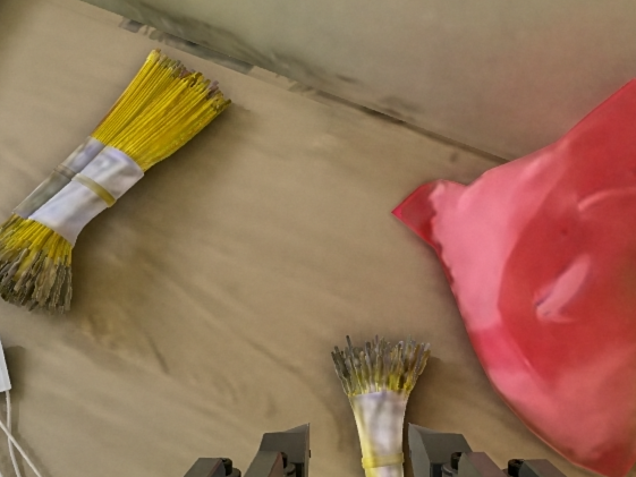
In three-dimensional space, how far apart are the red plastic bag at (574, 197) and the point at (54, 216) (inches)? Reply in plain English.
The point at (54, 216) lies at a distance from the red plastic bag at (574, 197) of about 8.2 inches.
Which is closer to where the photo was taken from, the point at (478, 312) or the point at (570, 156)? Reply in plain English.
Of the point at (478, 312) and the point at (570, 156), the one in front from the camera's view is the point at (570, 156).
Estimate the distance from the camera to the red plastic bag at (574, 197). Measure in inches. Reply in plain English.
Relative to the camera, the red plastic bag at (574, 197) sits at a depth of 8.8 inches.
